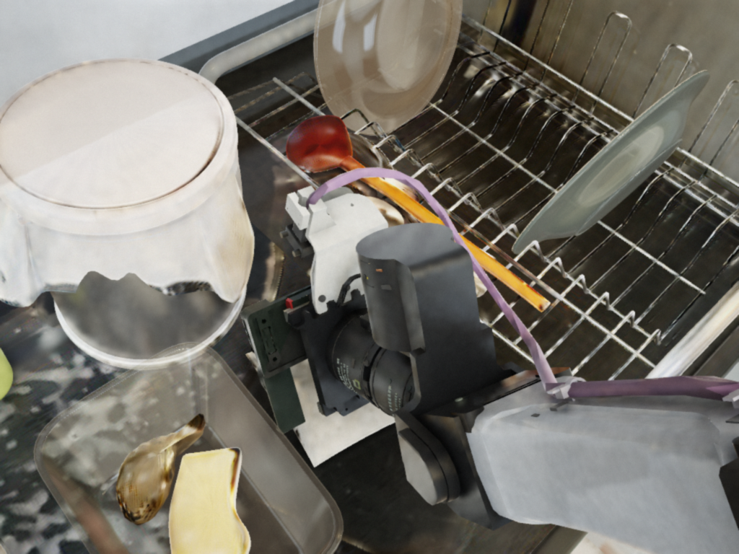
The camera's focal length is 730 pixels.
Input: How do the orange handled red spoon located at (x=325, y=133) and the metal dish rack located at (x=724, y=306) compare, which is closer to the camera? Tell me briefly.
Output: Should be the metal dish rack.
Input: How do point (x=73, y=178) and the plate located at (x=592, y=190) compare, which is closer to the camera? Tell me briefly.
Output: Should be point (x=73, y=178).
Input: How do point (x=413, y=264) and the pale yellow block located at (x=208, y=517) compare, which is closer to the camera? Tell me briefly.
Output: Should be point (x=413, y=264).
